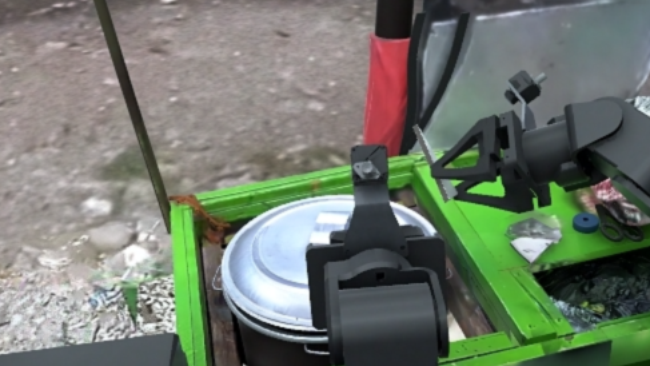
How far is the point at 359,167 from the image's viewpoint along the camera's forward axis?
54.6 centimetres

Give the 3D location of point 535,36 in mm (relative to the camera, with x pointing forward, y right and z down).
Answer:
(1214, 324, -224)

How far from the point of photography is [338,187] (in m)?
1.13

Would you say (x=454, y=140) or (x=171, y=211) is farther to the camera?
(x=454, y=140)

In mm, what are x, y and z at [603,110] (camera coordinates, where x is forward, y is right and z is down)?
(747, 264, -69)

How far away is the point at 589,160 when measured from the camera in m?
0.81

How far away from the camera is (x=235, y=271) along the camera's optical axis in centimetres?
94.2

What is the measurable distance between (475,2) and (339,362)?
2.715 ft

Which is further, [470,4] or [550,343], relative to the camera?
[470,4]

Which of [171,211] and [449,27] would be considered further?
[449,27]

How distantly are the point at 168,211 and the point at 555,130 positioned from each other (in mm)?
560

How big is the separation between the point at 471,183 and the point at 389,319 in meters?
0.42

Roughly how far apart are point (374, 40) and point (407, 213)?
29.7 centimetres

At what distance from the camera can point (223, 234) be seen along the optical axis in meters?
1.12

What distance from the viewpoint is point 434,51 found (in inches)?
46.52

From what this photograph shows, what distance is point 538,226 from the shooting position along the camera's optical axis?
3.209 feet

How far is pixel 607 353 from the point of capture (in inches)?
32.17
